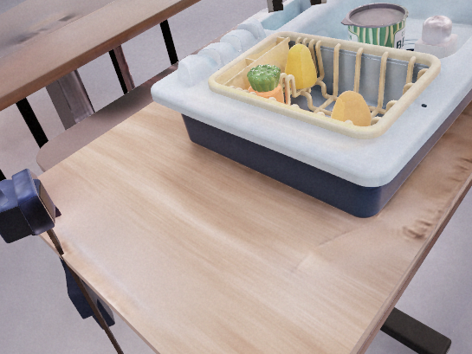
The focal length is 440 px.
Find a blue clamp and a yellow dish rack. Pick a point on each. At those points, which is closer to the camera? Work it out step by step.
Blue clamp: pixel (17, 196), depth: about 37.6 cm
Yellow dish rack: pixel (229, 85), depth: about 43.1 cm
Compare the depths: 37.6 < 43.1
Closer to the camera: blue clamp
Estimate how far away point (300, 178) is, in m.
0.396
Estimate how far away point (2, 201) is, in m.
0.383
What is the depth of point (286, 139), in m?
0.347
